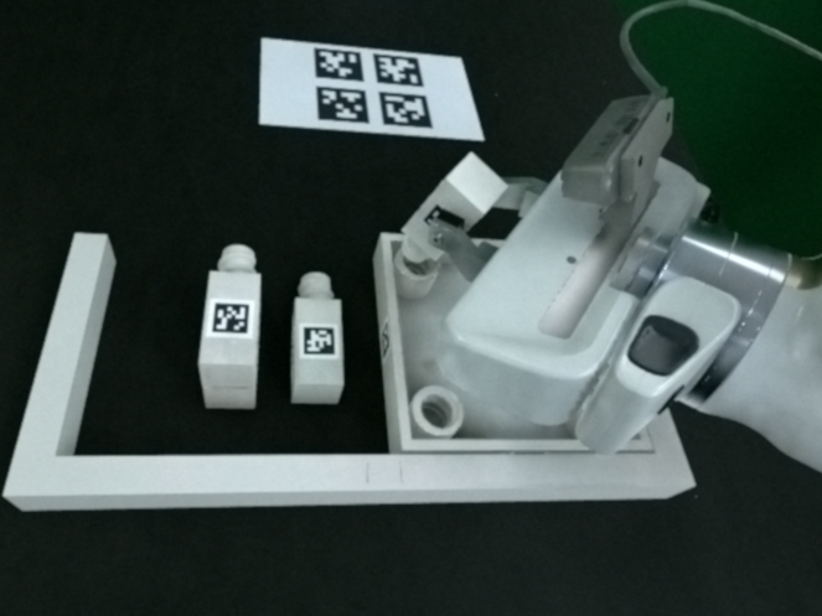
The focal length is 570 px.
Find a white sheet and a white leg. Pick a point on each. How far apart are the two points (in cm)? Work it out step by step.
White sheet: at (308, 82), depth ≈ 55.1 cm
White leg: at (318, 337), depth ≈ 36.5 cm
Gap across the image ≈ 23.3 cm
Depth gap = 55.1 − 36.5 = 18.6 cm
Distance = √(gap across the image² + depth gap²) = √(23.3² + 18.6²) = 29.8 cm
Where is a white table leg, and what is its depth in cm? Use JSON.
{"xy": [474, 196], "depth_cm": 32.5}
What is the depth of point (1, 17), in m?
0.531
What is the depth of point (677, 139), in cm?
59.7
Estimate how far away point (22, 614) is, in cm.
28.6
